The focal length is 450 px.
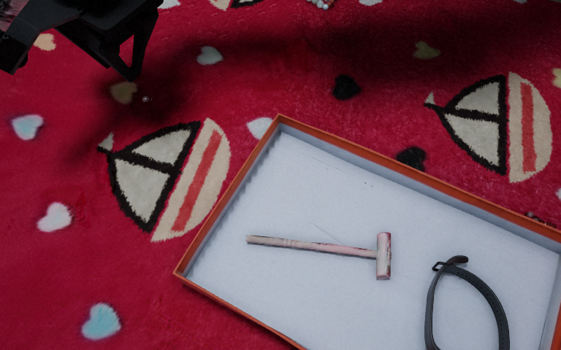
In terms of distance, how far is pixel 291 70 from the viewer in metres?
0.548

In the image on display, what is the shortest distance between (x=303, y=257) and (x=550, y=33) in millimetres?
426

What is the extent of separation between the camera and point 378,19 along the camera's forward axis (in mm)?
571

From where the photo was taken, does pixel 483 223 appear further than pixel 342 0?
No

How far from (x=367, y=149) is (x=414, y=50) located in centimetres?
18.3

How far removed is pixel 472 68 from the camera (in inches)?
20.89

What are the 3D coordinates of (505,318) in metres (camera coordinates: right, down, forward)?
(0.184, 0.117, 0.371)

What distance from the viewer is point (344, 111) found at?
508 mm

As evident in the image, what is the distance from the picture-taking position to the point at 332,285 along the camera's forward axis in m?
0.404

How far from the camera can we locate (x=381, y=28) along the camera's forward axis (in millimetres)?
563

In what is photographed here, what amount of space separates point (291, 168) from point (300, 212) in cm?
4.9

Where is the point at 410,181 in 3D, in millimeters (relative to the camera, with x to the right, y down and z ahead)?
(126, 6, 440)

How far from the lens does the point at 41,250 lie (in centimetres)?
41.6

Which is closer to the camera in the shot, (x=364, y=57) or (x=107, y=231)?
(x=107, y=231)

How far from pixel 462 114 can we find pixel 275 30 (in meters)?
0.242

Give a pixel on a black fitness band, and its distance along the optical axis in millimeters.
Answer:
(495, 301), 381 millimeters

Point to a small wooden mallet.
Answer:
[383,259]

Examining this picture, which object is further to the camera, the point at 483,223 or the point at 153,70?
the point at 153,70

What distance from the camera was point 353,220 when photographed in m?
0.434
